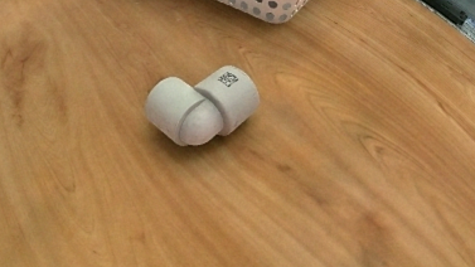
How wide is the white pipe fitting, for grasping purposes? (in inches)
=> Around 1.4 inches.
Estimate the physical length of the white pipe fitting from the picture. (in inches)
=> Around 2.8 inches.
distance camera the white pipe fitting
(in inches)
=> Around 6.2 inches.
